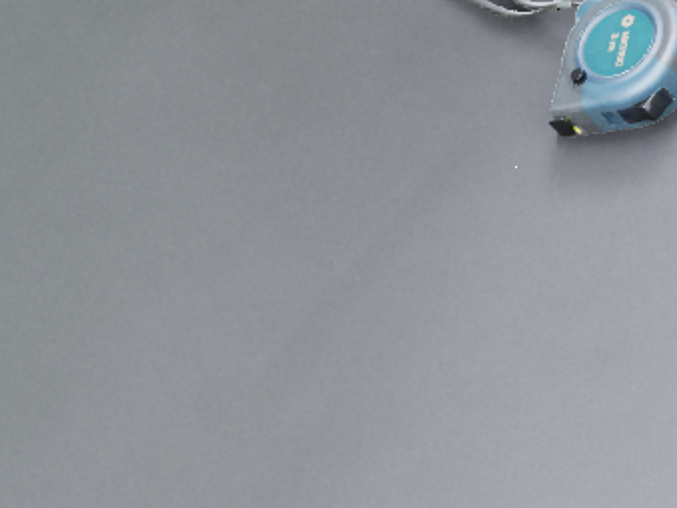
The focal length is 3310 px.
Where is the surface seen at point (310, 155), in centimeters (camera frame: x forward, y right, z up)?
(153.9, -1.3, 4.6)

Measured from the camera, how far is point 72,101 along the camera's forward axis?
5.337 ft

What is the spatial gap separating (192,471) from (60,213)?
177 mm

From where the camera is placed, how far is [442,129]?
151.0 centimetres

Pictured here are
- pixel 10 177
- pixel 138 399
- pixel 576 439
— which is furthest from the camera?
pixel 10 177

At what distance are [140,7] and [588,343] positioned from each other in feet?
1.121

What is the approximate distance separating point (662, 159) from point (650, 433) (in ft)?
0.440

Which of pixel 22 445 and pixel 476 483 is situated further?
pixel 22 445

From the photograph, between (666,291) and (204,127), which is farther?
(204,127)

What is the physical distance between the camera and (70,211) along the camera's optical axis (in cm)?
159.1

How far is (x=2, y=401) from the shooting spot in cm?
155.2

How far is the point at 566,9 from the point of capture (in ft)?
4.957

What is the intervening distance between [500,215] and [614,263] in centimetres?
6.6

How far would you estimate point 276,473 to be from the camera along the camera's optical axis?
4.781ft

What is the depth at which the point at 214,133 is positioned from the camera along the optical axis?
5.161ft

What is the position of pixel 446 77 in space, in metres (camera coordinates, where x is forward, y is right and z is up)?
(1.524, 0.050, 0.081)

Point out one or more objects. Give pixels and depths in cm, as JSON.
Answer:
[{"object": "blue tape measure", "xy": [632, 53], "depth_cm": 143.7}]

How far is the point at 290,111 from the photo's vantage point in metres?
1.558
